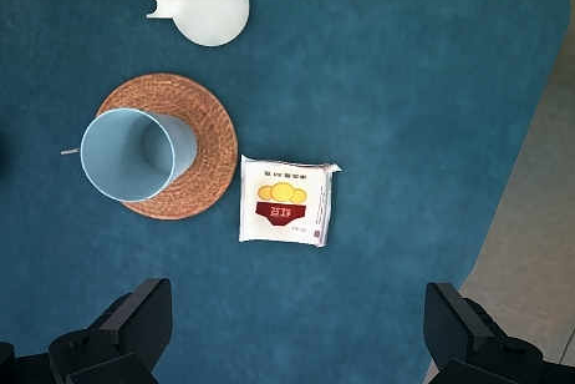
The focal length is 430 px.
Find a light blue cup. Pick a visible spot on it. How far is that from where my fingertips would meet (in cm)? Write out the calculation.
Where the fingertips would meet: pixel (297, 299), depth ≈ 15.2 cm
Light blue cup: pixel (136, 145), depth ≈ 44.7 cm
Ahead = object depth - fingertip depth = 44.7 - 15.2 = 29.5 cm
Right of the fingertips ≈ -16.7 cm
Down from the fingertips ≈ -8.1 cm
Distance = √(ahead² + right² + down²) = √(29.5² + (-16.7)² + (-8.1)²) = 34.9 cm
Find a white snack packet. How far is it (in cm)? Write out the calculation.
Location: (301, 197)
Opposite edges: (241, 198), (330, 206)
Size in pixels = √((330 - 241)² + (206 - 198)²) = 89 px
Actual size ≈ 9.4 cm
Depth = focal length · actual size / size in pixels = 430 · 9.4 / 89 = 45.4 cm
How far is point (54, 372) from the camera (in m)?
0.094
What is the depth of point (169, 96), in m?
0.450
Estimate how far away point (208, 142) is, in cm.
45.7
